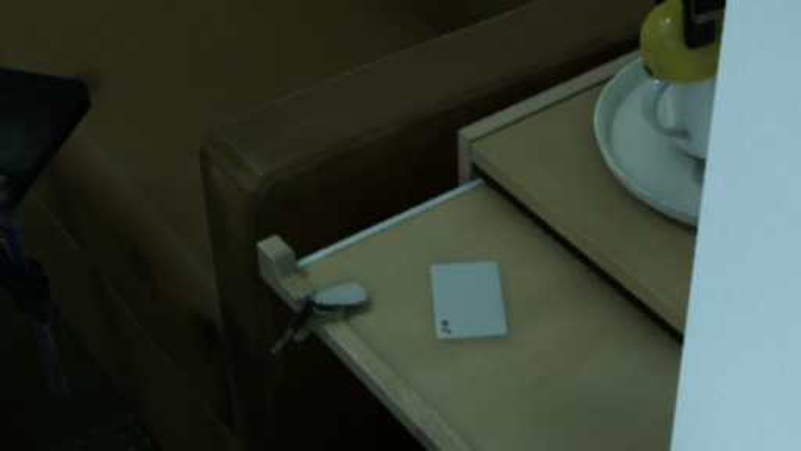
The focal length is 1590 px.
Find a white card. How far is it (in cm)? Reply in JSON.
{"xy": [457, 288], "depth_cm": 125.8}
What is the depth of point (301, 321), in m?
1.22
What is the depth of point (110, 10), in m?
2.02
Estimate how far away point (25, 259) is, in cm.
130.1
